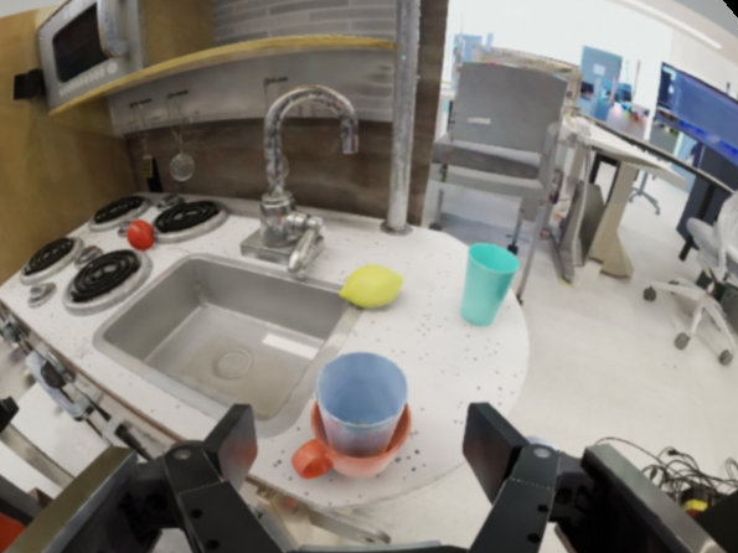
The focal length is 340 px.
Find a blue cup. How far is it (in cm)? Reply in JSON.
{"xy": [365, 407], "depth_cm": 22.2}
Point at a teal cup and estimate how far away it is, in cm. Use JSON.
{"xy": [480, 293], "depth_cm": 28.3}
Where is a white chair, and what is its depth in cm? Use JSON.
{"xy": [727, 258], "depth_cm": 78.6}
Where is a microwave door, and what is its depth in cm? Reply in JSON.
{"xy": [76, 48], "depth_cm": 27.1}
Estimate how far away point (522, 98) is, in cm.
67.4
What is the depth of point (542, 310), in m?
1.220
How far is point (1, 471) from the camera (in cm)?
63.4
